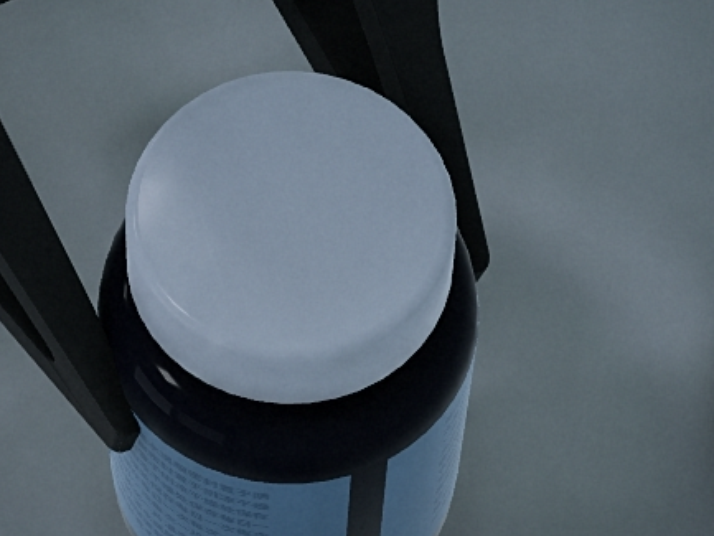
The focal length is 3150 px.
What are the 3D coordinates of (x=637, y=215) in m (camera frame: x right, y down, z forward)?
(0.049, -0.009, 0.548)

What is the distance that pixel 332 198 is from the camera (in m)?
0.404

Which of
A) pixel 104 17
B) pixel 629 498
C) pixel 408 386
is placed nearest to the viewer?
pixel 408 386

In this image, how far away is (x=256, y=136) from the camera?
407 millimetres

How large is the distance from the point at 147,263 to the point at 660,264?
0.164 metres

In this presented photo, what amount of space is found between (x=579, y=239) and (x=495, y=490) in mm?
51

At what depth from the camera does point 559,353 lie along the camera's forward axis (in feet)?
1.750

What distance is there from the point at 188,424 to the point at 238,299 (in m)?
0.024

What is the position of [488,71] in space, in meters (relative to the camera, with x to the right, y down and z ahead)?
(0.023, -0.035, 0.560)

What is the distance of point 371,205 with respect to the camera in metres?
0.403

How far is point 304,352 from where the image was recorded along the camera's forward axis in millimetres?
394

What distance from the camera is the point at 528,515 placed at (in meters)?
0.518

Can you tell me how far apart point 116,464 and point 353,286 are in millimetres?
69

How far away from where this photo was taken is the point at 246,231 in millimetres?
401

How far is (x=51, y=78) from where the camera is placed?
55.5 centimetres

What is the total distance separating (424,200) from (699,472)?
0.136 m

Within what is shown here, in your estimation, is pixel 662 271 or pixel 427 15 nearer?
pixel 427 15

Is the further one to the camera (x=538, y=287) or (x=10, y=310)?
(x=538, y=287)

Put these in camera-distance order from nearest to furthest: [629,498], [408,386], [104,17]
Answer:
[408,386], [629,498], [104,17]

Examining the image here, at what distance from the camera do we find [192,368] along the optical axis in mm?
404

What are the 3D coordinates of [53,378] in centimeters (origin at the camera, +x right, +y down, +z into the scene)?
(-4.2, 1.5, 43.6)

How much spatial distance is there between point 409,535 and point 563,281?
0.101m
